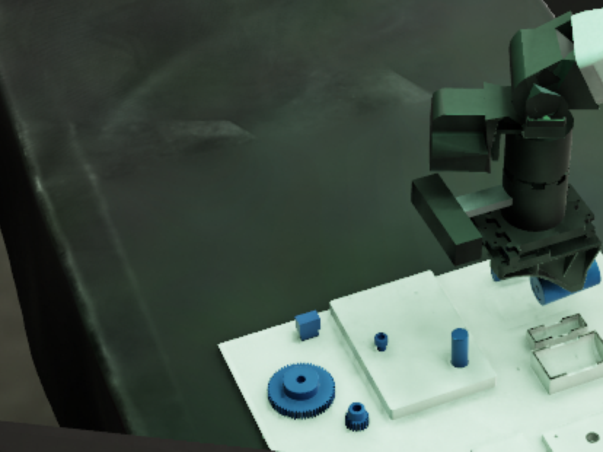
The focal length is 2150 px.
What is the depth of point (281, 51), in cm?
235.1
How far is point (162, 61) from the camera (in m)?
2.345
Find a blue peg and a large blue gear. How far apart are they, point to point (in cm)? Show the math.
Blue peg: at (458, 360), depth ≈ 196.7 cm
Large blue gear: at (294, 397), depth ≈ 195.2 cm
Difference in the image plane ≈ 15.2 cm
Depth difference = 196.7 − 195.2 = 1.5 cm
Distance = √(difference in the image plane² + depth difference²) = √(15.2² + 1.5²) = 15.3 cm
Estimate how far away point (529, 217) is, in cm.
186.9
